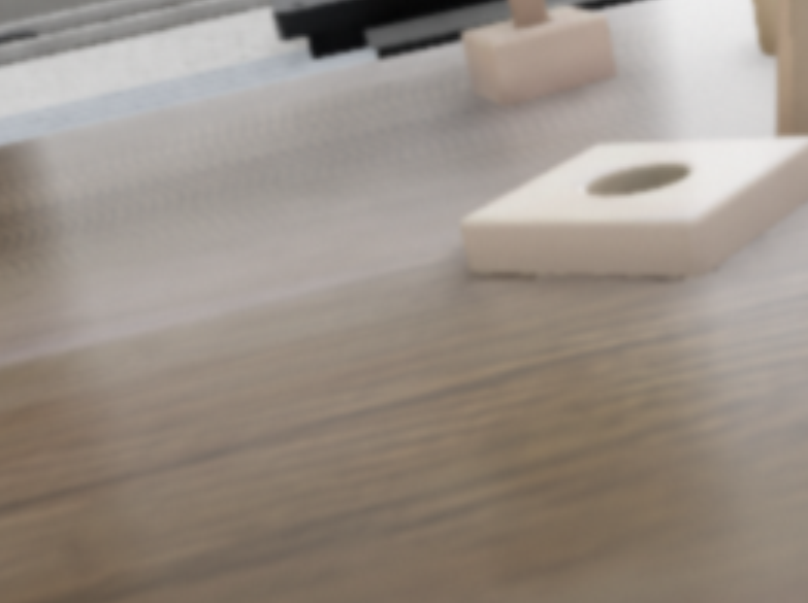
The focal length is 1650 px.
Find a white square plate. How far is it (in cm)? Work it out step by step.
Location: (701, 199)
Endpoints: (464, 217), (801, 205)
Size in pixels = √((801 − 464)² + (217 − 205)²) = 337 px
Real size ≈ 5.5 cm
Depth = focal length × real size / size in pixels = 1650 × 5.5 / 337 = 26.9 cm
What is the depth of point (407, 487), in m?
0.196
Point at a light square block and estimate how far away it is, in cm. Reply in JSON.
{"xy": [580, 41], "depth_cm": 39.9}
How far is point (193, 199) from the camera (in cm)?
37.2
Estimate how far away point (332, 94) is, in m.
0.465
